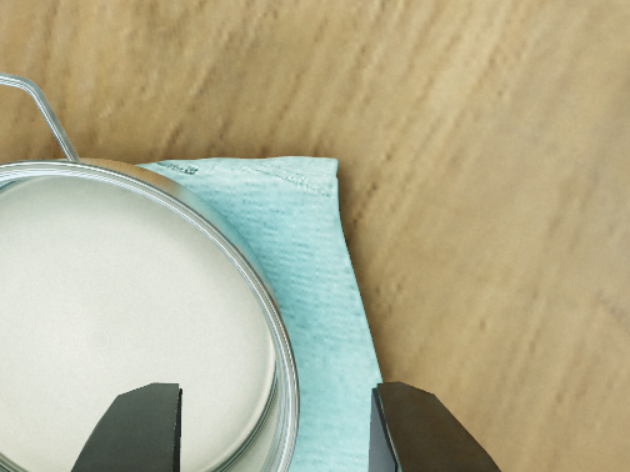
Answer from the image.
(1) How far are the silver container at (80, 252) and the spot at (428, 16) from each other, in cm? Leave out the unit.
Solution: 9.4
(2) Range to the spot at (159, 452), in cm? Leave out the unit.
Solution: 18.7
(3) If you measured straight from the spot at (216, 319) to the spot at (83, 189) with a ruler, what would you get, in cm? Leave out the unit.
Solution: 4.2
